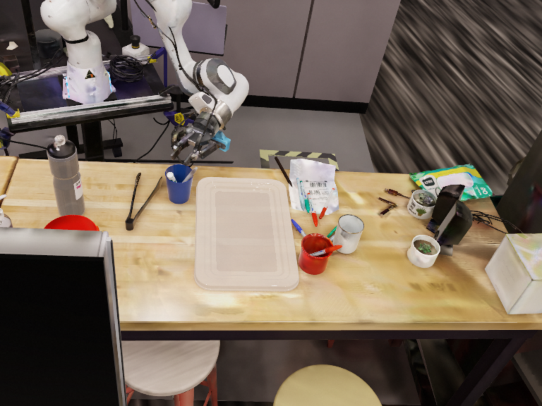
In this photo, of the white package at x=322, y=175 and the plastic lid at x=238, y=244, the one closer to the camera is the plastic lid.
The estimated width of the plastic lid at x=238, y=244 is 0.9 ft.
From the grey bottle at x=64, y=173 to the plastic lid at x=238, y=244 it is 1.6 ft.
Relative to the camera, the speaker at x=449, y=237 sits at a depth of 5.2 ft.
